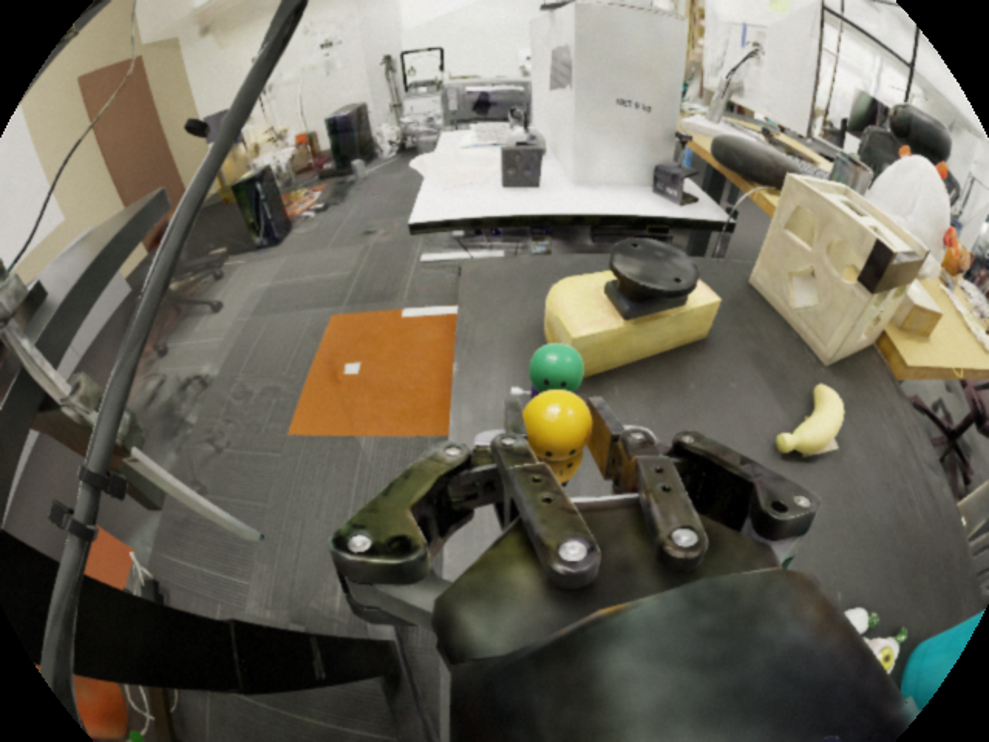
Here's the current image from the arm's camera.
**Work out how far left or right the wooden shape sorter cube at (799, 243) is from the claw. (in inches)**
right: 11.1 in

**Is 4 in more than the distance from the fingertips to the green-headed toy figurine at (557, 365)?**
yes

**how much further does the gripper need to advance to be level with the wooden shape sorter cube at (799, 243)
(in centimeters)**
13.6 cm

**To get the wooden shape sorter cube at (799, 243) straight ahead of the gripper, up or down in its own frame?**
up

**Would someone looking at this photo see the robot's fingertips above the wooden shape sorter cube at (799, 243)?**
no

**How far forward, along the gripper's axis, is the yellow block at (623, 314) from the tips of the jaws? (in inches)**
3.9 in

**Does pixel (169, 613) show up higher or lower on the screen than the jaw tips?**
lower

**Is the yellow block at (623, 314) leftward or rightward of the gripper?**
right

